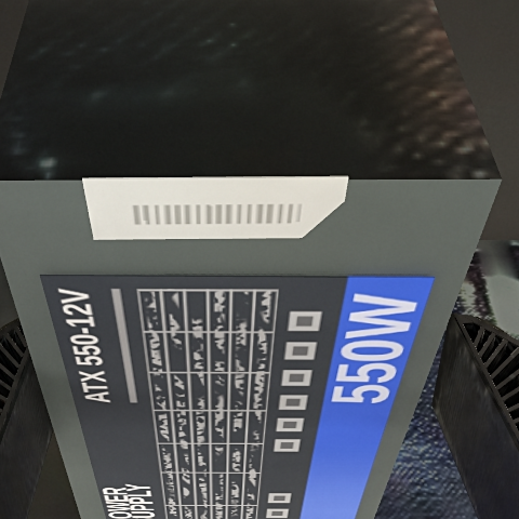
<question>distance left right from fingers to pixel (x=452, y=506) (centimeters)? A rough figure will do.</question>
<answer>8 cm right</answer>
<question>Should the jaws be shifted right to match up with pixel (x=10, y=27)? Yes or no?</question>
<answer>no</answer>
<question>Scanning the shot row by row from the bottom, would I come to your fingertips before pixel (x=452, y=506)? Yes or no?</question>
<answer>no</answer>
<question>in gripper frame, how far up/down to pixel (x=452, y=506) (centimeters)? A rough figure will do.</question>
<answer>9 cm down</answer>
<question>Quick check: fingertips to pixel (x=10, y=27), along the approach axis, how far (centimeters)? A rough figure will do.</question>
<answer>roughly 11 cm</answer>
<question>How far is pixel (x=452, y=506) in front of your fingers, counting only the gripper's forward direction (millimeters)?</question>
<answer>roughly 27 mm</answer>
